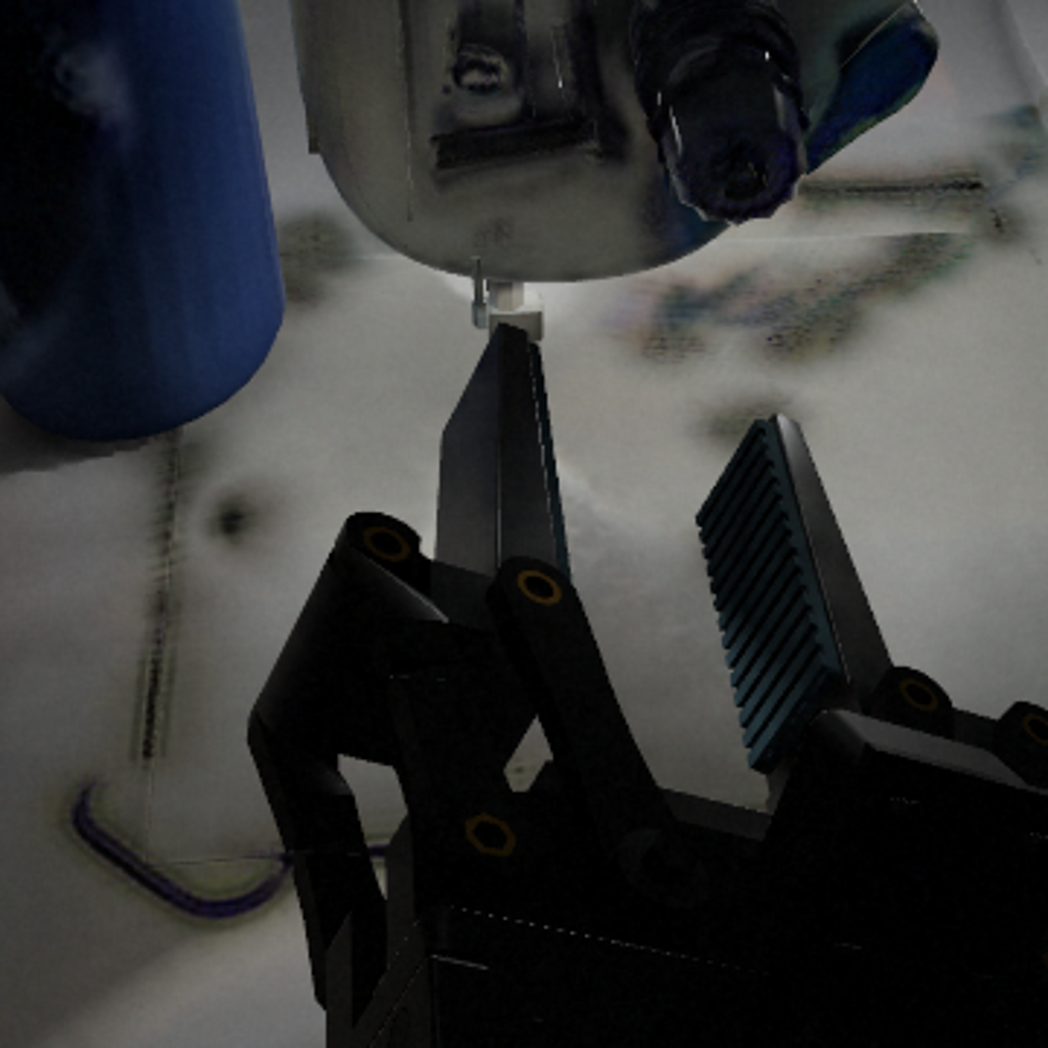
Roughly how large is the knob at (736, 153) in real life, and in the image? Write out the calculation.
Physical size ≈ 2.4 cm
Endpoints: (712, 61), (753, 217)
Size in the image = √((753 - 712)² + (217 - 61)²) = 161 px
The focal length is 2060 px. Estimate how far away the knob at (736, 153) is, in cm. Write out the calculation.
Depth = focal length · physical size / size in the image = 2060 · 2.4 / 161 = 30.7 cm
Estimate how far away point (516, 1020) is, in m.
0.198
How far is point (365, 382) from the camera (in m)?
0.456
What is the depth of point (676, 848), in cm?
22.5
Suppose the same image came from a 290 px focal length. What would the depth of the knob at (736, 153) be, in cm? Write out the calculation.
Depth = focal length · physical size / size in the image = 290 · 2.4 / 161 = 4.3 cm
